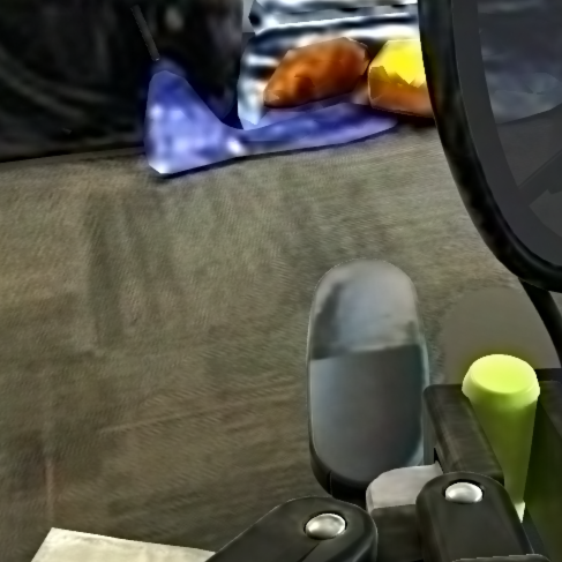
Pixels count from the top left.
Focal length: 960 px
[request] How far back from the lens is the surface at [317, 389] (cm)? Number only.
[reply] 66.1
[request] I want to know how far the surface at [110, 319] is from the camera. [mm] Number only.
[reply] 1801
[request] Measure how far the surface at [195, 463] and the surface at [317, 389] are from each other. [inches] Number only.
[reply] 33.3
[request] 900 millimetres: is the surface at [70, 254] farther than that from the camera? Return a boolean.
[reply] True
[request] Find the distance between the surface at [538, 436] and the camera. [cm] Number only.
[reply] 15.4
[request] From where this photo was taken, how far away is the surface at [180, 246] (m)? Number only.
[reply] 1.994
